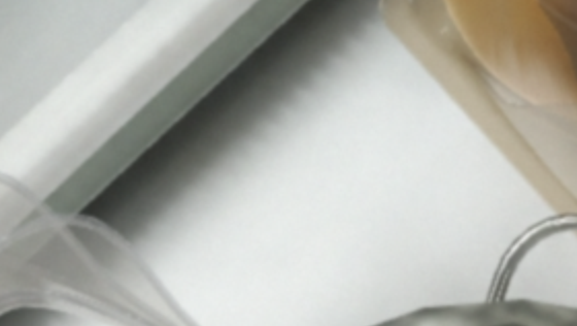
distance camera the point at <507, 312>
24.1 cm
Let me know the depth of the point at <400, 217>.
31.4 cm
Is distance camera to the point at <75, 159> smaller than 44 cm?
yes
the depth at the point at <260, 186>?
33.5 cm
